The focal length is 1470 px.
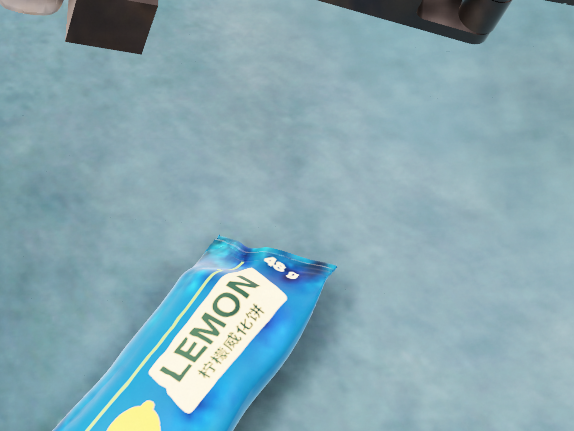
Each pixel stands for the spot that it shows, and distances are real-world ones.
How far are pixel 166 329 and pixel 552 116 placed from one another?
0.594 ft

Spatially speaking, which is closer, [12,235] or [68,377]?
[68,377]

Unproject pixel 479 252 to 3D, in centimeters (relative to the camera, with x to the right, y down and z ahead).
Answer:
(6.8, 1.3, 52.2)

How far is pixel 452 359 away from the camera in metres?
0.493

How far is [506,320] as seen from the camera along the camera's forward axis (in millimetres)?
502

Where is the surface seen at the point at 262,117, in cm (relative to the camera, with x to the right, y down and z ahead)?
(-1.0, -3.8, 57.4)

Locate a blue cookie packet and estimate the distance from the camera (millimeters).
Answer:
[191, 410], 456 millimeters

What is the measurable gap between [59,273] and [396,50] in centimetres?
16.6

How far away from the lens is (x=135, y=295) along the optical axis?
52.2 centimetres

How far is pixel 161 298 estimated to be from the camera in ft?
1.706

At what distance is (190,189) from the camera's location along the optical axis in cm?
55.3

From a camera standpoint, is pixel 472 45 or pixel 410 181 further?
pixel 472 45

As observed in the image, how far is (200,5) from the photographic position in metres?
0.620

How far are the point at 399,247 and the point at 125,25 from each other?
0.435ft

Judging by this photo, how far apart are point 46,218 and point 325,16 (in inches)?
5.85

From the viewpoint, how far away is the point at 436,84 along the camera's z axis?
57.9 cm

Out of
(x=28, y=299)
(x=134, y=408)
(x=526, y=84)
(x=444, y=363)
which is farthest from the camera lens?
(x=526, y=84)

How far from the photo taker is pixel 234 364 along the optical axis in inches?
18.34
